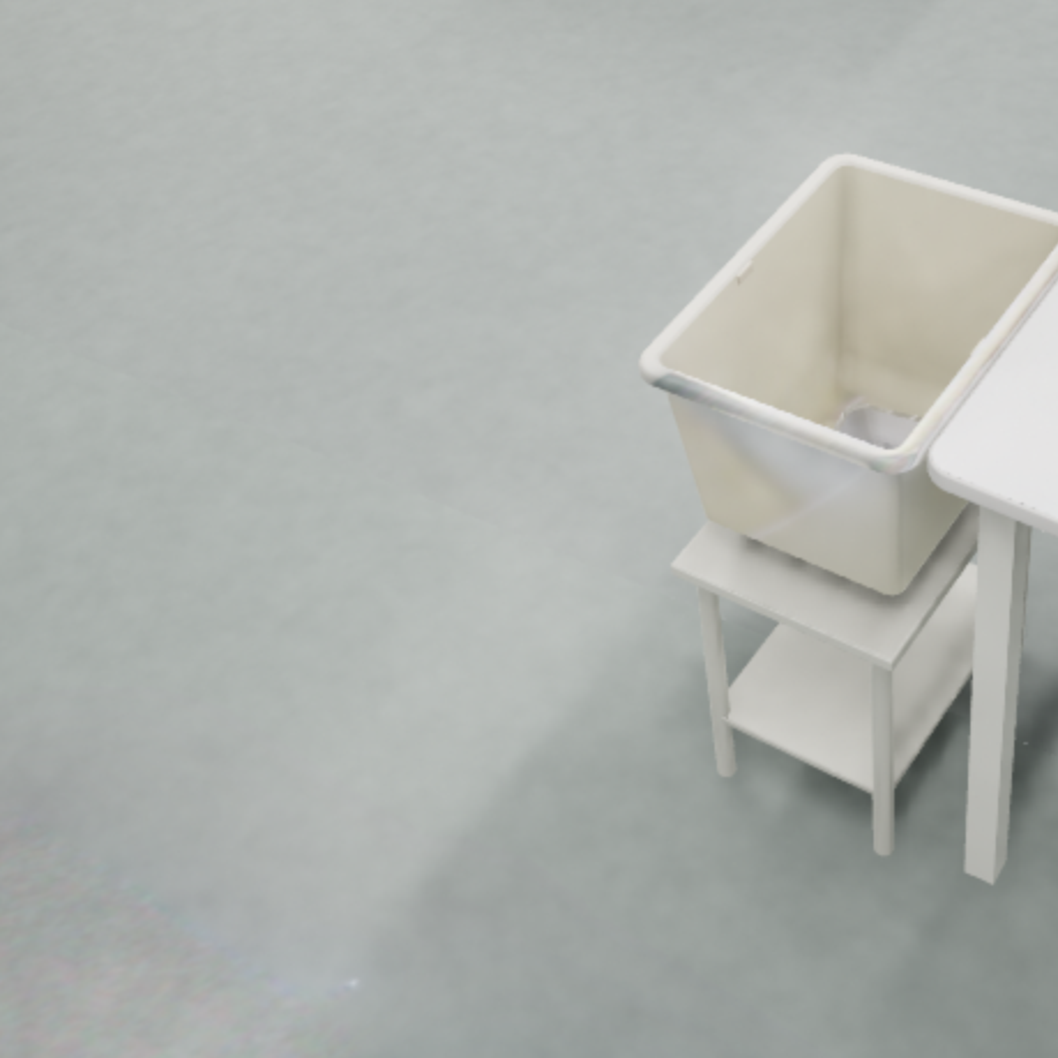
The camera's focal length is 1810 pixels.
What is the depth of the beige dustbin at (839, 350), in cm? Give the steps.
Real span: about 47.9 cm
Opposite edges: (755, 539), (920, 172)
Apparent span = sqrt((920 - 755)^2 + (539 - 172)^2) = 402 px
Depth = focal length * real span / apparent span = 1810 * 47.9 / 402 = 215.7 cm
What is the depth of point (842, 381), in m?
2.343
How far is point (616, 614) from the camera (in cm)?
269.8
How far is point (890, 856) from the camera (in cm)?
234.0
